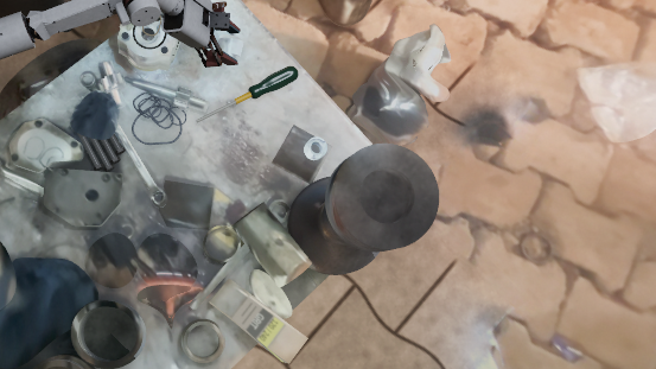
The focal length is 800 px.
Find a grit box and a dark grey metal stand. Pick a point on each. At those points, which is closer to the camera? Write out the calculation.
Grit box: pixel (255, 319), depth ≈ 135.1 cm
Dark grey metal stand: pixel (342, 236), depth ≈ 114.4 cm
Depths: 114.4 < 135.1
Answer: dark grey metal stand
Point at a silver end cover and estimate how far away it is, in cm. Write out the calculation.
Position in the image: (36, 156)
Edge pixels: (10, 154), (69, 136)
Span in pixels = √((69 − 10)² + (154 − 136)²) = 62 px
True span ≈ 10.3 cm
Distance from the camera = focal length × true span ÷ span in pixels = 800 × 10.3 ÷ 62 = 132.9 cm
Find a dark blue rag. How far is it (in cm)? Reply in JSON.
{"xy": [61, 297], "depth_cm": 131.7}
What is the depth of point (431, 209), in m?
1.12
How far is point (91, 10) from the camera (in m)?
1.12
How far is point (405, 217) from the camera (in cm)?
111.5
